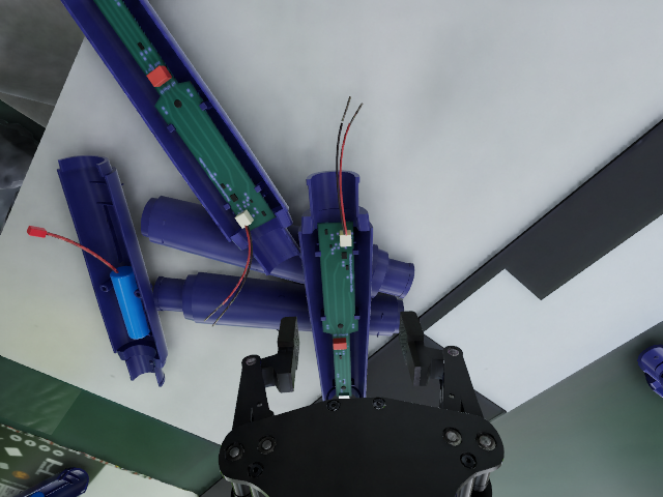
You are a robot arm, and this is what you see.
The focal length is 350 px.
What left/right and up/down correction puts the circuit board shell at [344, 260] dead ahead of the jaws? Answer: Left by 0.1 centimeters, up by 2.2 centimeters.
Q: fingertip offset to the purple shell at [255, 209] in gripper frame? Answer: Left by 4.9 centimeters, up by 4.9 centimeters, forward by 4.2 centimeters.
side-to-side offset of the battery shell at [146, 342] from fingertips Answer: Left by 14.5 centimeters.
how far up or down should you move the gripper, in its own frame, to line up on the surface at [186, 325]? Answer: Down by 5.2 centimeters.
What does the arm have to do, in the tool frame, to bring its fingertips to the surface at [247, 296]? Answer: Left by 6.3 centimeters, down by 1.5 centimeters, forward by 5.2 centimeters.
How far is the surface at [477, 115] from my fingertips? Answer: 13.3 centimeters.
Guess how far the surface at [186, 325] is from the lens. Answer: 26.1 centimeters.
